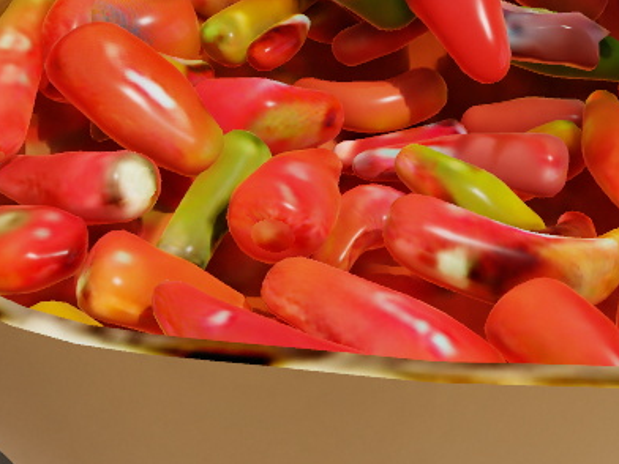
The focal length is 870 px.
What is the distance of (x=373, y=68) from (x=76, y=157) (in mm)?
179

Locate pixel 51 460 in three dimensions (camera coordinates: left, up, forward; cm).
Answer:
(6.9, -6.1, 24.1)

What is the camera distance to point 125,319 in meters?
0.297

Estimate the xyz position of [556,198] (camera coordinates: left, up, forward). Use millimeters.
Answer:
(-113, 15, 390)

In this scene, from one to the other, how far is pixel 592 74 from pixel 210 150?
7.30 inches

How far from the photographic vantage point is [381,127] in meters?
0.398

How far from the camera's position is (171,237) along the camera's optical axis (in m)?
0.332

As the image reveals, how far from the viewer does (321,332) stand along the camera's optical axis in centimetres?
28.2

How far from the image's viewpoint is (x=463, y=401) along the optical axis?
0.490ft

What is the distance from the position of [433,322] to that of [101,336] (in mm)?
142

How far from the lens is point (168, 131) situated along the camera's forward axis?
0.334 m

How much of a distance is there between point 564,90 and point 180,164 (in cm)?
19.8

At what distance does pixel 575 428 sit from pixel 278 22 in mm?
274

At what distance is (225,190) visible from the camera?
34.2 cm

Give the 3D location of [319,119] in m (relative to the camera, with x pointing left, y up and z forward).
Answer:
(-0.004, 0.049, 0.372)

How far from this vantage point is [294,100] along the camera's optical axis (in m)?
0.368

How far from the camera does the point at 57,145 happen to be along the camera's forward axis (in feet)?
1.262

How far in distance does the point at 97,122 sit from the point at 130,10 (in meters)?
0.061
